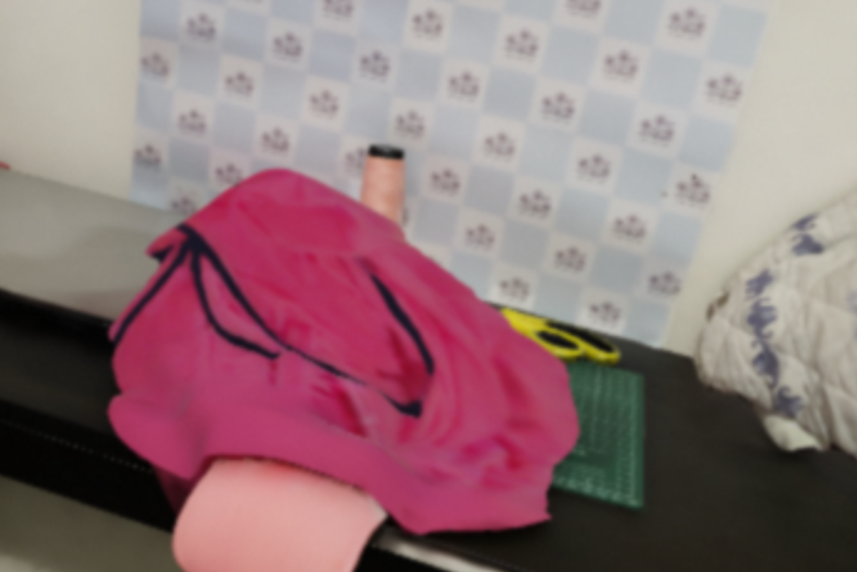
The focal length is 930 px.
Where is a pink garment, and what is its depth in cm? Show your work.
Position in the image: (202, 359)
Edges: (109, 335), (563, 365)
Span in the image = sqrt((563 - 109)^2 + (365 - 335)^2) = 455 px
Real span ≈ 31.5 cm
Distance = focal length * real span / span in the image = 930 * 31.5 / 455 = 64.4 cm
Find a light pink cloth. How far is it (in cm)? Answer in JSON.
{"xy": [237, 550], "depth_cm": 49.5}
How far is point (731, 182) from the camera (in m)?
0.807
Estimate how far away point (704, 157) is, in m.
0.803
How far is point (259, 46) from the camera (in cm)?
87.6
